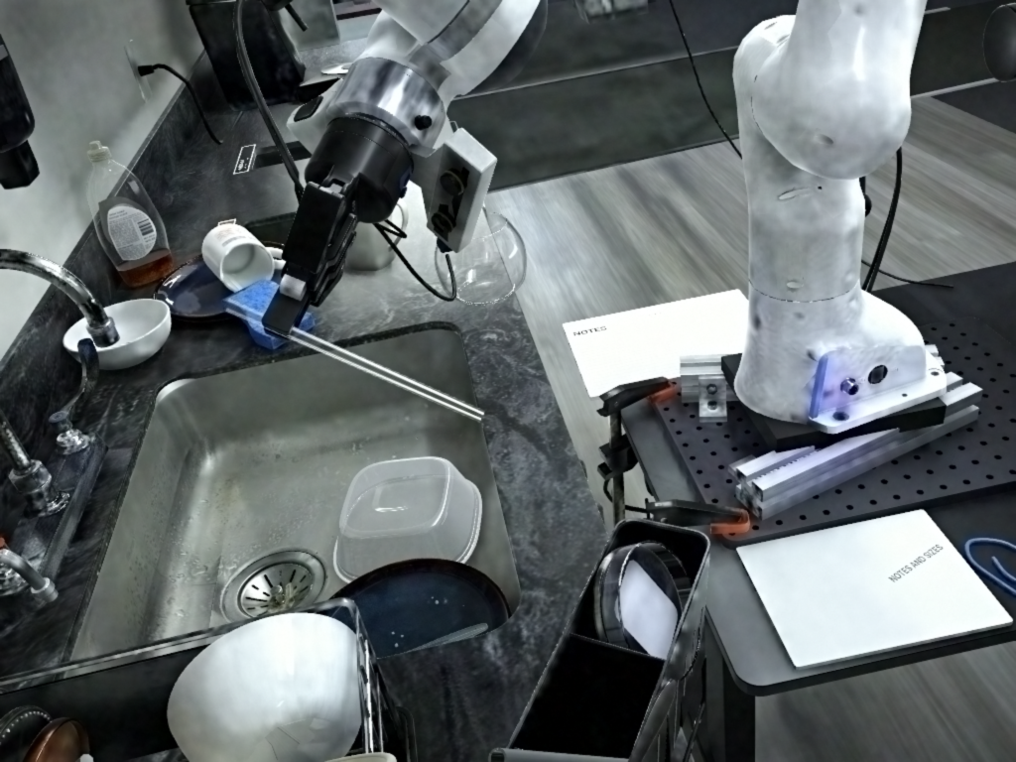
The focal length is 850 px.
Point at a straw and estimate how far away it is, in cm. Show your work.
Location: (468, 409)
Edges: (225, 303), (482, 416)
Apparent span = sqrt((482 - 225)**2 + (416 - 303)**2) = 281 px
True span ~ 20.5 cm
Depth = focal length * true span / apparent span = 850 * 20.5 / 281 = 62.0 cm
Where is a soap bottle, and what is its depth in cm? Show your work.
Location: (129, 242)
Edges: (96, 162), (155, 279)
Apparent span = sqrt((155 - 96)**2 + (279 - 162)**2) = 131 px
True span ~ 19.4 cm
Depth = focal length * true span / apparent span = 850 * 19.4 / 131 = 125.9 cm
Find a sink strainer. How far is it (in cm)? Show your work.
Location: (265, 596)
Edges: (240, 597), (312, 580)
Apparent span = sqrt((312 - 240)**2 + (597 - 580)**2) = 74 px
True span ~ 8.3 cm
Depth = focal length * true span / apparent span = 850 * 8.3 / 74 = 95.3 cm
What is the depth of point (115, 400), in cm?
106.9
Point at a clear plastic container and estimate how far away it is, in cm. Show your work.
Location: (455, 501)
Edges: (338, 526), (482, 502)
Apparent span = sqrt((482 - 338)**2 + (526 - 502)**2) = 146 px
True span ~ 17.4 cm
Depth = focal length * true span / apparent span = 850 * 17.4 / 146 = 101.3 cm
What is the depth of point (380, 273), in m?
1.27
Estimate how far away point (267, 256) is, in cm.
125.6
